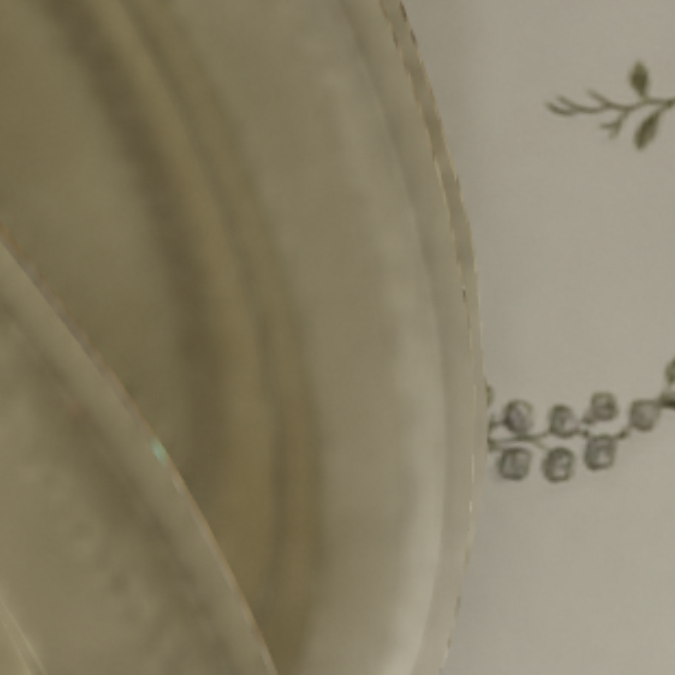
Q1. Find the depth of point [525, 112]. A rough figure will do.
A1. 8 inches

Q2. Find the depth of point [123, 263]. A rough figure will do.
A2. 6 inches

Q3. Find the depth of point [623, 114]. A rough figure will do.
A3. 8 inches

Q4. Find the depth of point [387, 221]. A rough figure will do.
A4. 4 inches

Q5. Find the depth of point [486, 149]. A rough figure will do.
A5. 8 inches

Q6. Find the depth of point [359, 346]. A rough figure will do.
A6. 5 inches

